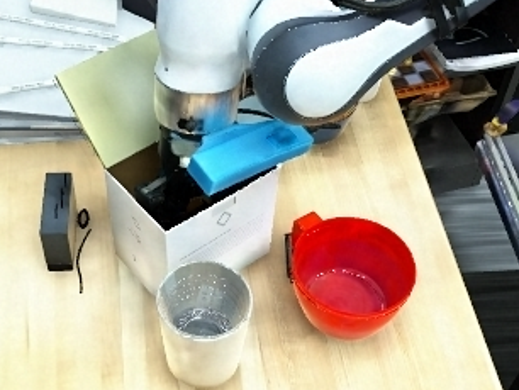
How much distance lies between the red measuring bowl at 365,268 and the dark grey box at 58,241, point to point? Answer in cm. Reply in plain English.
Somewhere around 36.8 cm.

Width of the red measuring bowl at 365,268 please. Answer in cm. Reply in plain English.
roughly 13.7 cm

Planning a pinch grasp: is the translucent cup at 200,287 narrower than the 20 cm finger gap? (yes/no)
yes

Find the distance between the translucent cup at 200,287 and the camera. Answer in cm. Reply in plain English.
88.4 cm from the camera.

